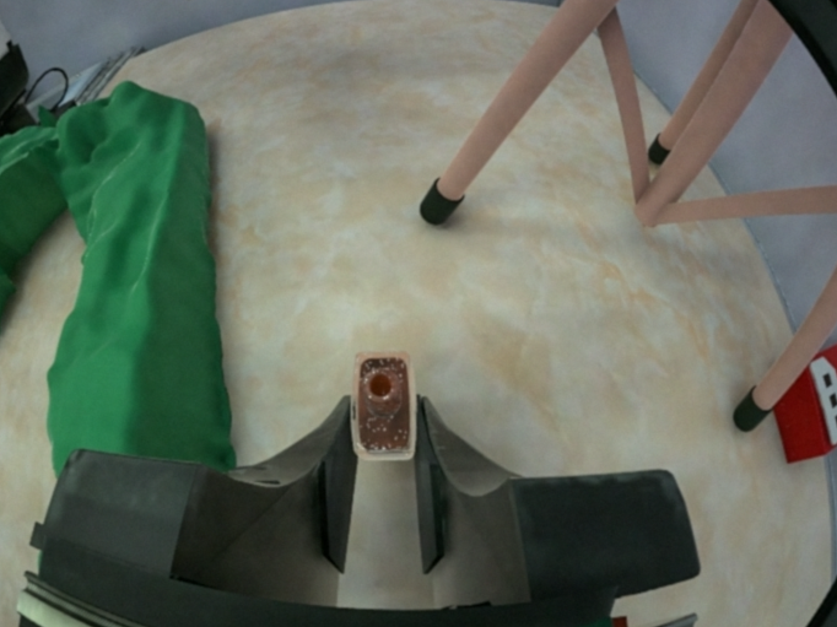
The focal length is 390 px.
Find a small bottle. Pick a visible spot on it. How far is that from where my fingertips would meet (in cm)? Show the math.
Where the fingertips would meet: at (385, 392), depth ≈ 14.2 cm
Small bottle: at (379, 377), depth ≈ 11.5 cm
Forward = object depth - fingertip depth = 11.5 - 14.2 = -2.7 cm
Right of the fingertips ≈ -0.1 cm
Down from the fingertips ≈ -0.7 cm
Straight-line distance = √(forward² + right² + down²) = √((-2.7)² + (-0.1)² + (-0.7)²) = 2.8 cm
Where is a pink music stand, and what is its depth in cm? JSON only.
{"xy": [705, 119], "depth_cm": 11.6}
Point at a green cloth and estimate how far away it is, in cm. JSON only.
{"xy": [149, 212], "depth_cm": 18.9}
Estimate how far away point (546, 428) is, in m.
0.179
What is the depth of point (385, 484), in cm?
17.2
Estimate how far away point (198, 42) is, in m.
0.379
